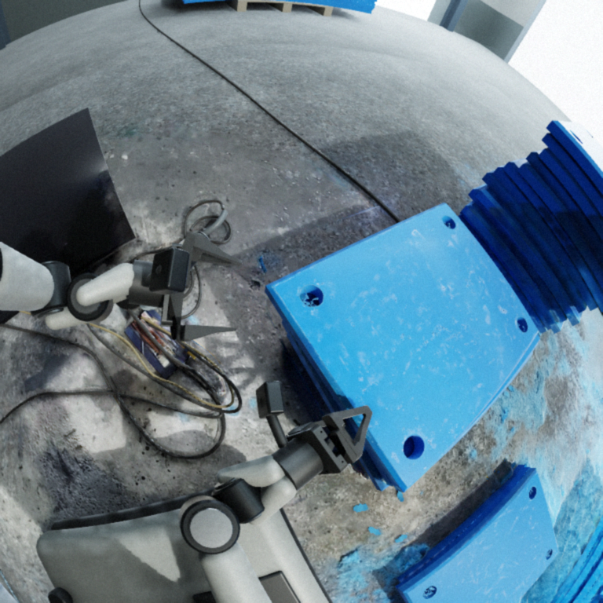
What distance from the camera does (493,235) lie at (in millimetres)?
593

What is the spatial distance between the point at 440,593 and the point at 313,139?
1.442 m

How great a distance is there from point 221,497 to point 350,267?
39.9 centimetres

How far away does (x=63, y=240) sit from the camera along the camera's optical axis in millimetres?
646

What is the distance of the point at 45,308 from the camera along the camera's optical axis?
0.255 meters

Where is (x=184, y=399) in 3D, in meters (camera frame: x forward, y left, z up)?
(0.582, 0.250, -0.209)

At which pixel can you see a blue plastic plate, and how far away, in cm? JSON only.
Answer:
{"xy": [483, 575], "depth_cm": 41.6}

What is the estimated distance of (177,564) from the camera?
29.1 cm

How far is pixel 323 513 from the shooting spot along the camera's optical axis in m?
0.532

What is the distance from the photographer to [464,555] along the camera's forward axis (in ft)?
1.445

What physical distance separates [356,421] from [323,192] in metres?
0.705

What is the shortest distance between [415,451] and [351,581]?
16.07 inches

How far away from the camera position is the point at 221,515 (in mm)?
244

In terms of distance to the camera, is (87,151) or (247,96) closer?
(87,151)

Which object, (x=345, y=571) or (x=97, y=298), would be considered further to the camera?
(x=345, y=571)

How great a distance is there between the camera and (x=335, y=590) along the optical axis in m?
0.450

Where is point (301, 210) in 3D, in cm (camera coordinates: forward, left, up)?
(84.1, -0.1, 26.6)

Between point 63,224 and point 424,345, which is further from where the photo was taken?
point 63,224
